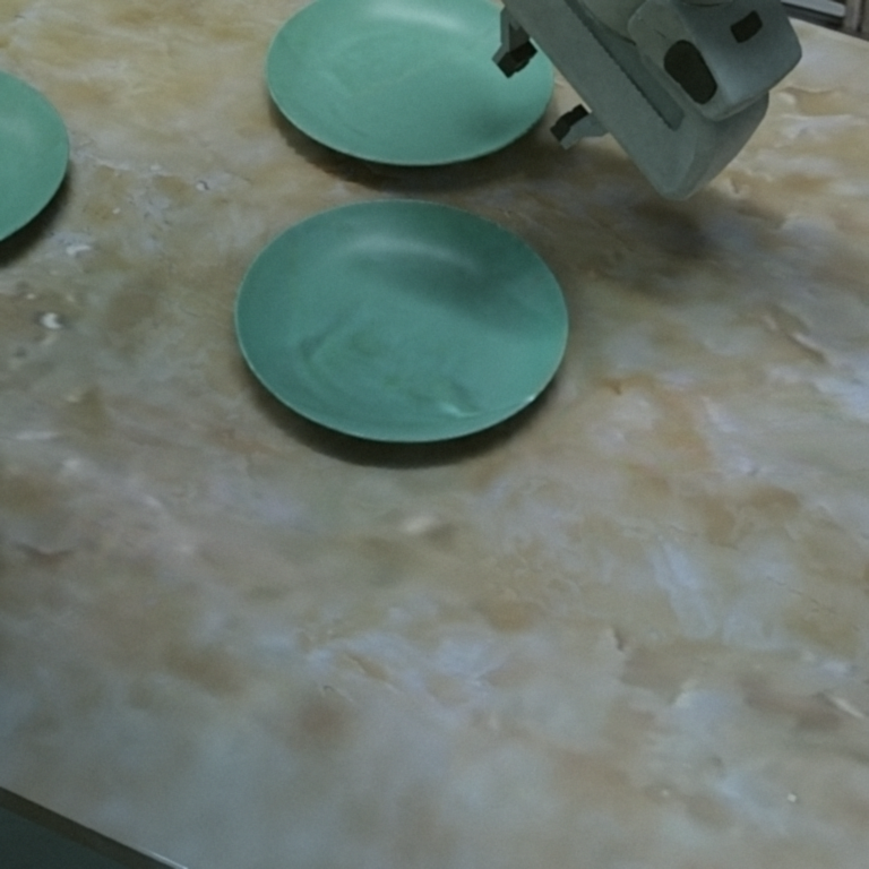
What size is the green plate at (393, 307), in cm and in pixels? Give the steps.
Physical size ≈ 17.7 cm
Edges: (234, 321), (567, 321)
Size in the image = 567 - 234 = 333 px
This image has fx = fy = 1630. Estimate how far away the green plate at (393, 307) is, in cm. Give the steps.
Distance from the camera = focal length * physical size / size in the image = 1630 * 17.7 / 333 = 86.6 cm
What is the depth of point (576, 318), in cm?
89.7
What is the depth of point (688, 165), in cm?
83.4
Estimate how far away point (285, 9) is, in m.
1.060
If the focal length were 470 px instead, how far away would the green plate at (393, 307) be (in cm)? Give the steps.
Distance from the camera = focal length * physical size / size in the image = 470 * 17.7 / 333 = 25.0 cm
